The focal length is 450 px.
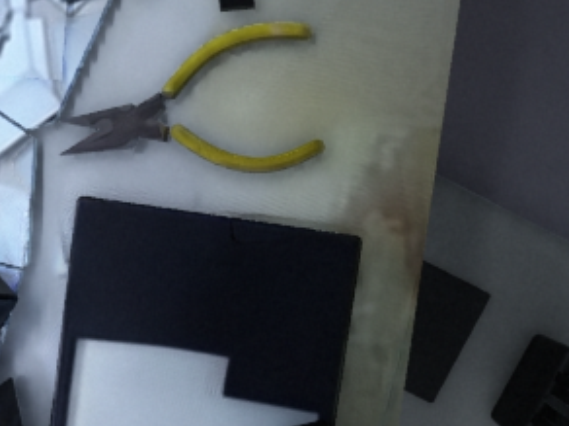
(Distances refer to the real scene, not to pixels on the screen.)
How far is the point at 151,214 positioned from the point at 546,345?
0.70 metres

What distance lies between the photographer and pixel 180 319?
0.674 ft

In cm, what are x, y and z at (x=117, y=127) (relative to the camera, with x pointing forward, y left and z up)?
(20.2, 7.7, 3.8)

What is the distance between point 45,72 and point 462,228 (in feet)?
2.16

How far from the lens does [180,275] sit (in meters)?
0.20

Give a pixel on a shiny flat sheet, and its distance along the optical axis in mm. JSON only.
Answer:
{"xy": [12, 20], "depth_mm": 196}

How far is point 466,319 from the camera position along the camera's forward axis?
722 millimetres

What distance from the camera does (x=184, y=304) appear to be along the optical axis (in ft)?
0.67

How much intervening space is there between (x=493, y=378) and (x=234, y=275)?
678mm

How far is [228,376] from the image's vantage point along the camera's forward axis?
0.21 metres

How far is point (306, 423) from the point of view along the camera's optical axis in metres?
0.21

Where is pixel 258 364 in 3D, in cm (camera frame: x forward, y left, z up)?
(20.8, 1.4, -7.3)

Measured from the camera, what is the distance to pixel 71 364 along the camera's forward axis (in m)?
0.20

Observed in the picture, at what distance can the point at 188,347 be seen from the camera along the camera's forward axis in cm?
20.6
